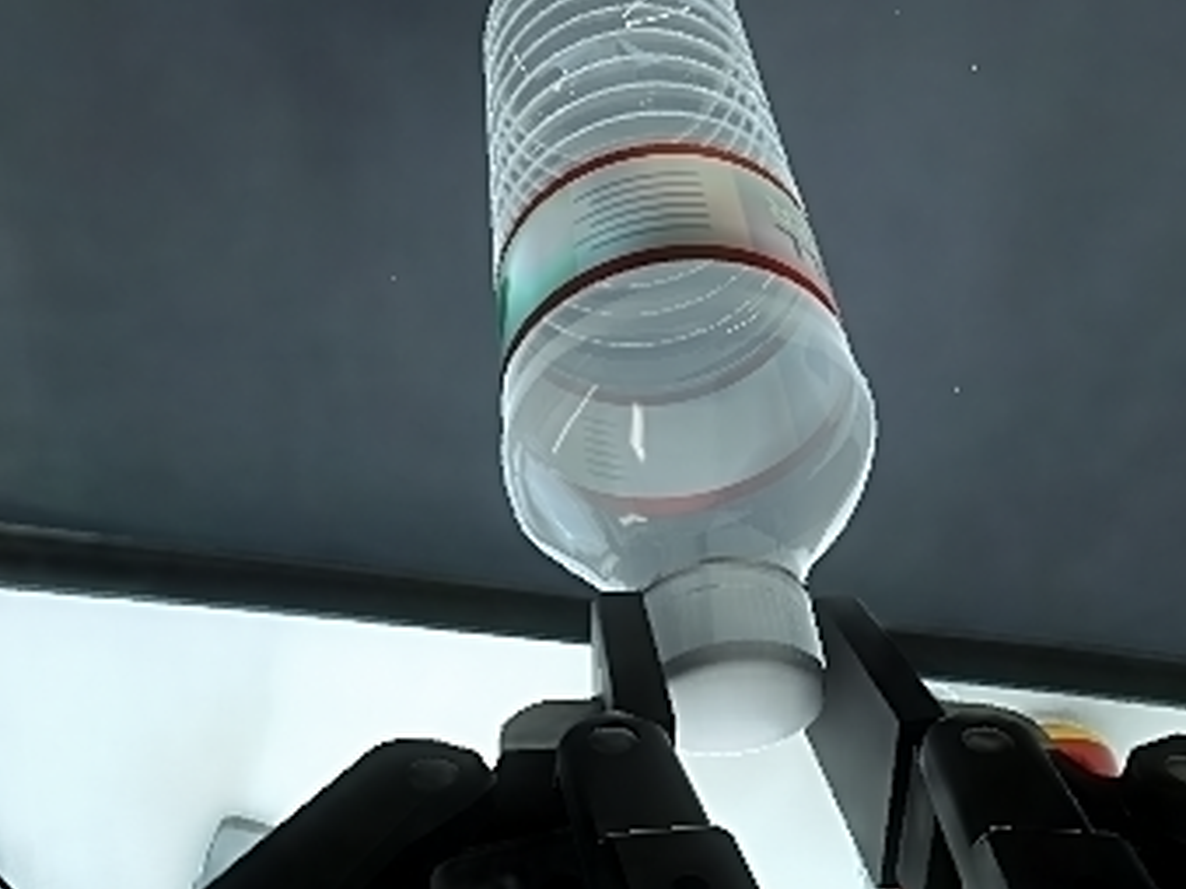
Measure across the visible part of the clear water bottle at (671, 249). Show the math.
True size ≈ 5.6 cm
Opposite edges: (493, 259), (814, 242)
Apparent size = √((814 - 493)² + (259 - 242)²) = 321 px
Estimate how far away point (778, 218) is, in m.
0.197
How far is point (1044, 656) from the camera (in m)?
0.501
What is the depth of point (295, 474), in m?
0.431
